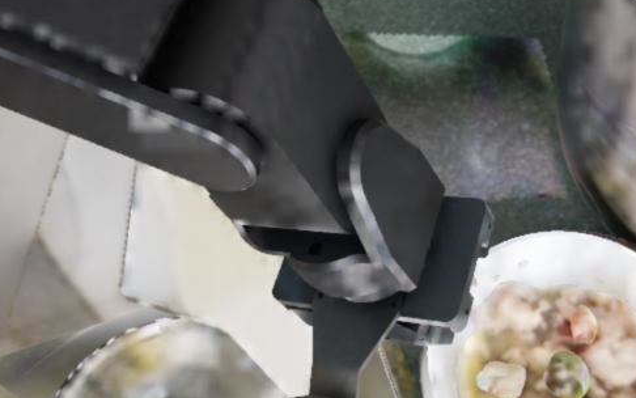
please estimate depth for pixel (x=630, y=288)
Pixel (x=630, y=288) sits about 0.557m away.
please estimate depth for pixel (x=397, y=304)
Pixel (x=397, y=304) sits about 0.447m away.
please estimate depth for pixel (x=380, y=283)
Pixel (x=380, y=283) sits about 0.428m away.
